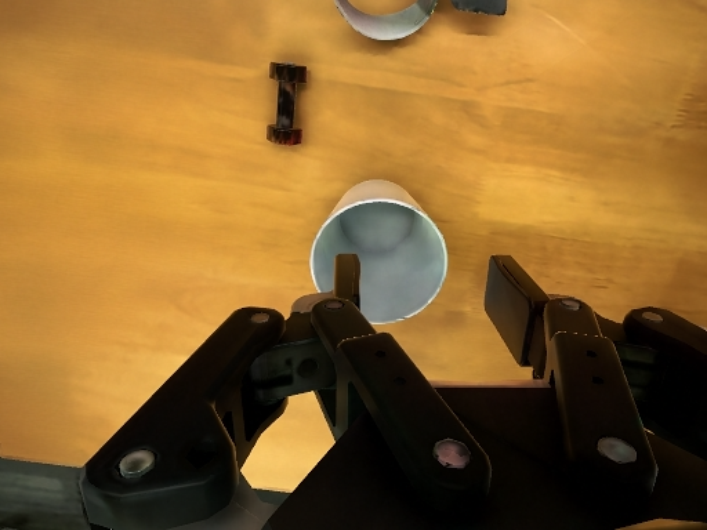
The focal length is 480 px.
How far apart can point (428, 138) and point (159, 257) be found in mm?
215

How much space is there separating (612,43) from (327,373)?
0.289 metres

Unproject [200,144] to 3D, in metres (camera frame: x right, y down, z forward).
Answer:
(-0.104, -0.082, 0.328)

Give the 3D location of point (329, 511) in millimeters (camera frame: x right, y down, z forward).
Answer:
(-4, 36, 71)

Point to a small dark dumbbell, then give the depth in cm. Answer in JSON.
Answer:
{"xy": [290, 131], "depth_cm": 30.3}

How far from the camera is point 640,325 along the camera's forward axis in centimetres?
11.9

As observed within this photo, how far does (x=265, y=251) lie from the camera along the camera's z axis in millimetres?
360

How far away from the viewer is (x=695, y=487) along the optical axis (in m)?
0.076

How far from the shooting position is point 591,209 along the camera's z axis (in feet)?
1.117

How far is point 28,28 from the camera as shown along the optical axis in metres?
0.301

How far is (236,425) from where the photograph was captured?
0.102 metres

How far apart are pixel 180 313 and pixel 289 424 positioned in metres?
0.138

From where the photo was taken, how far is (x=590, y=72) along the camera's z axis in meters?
0.303

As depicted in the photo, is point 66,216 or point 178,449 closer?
point 178,449

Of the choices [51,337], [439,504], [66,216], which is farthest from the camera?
[51,337]

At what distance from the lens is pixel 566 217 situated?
13.52 inches

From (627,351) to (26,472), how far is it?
1867 millimetres

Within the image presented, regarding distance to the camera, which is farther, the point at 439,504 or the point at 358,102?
the point at 358,102

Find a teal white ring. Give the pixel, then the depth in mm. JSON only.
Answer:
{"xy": [372, 29], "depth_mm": 273}
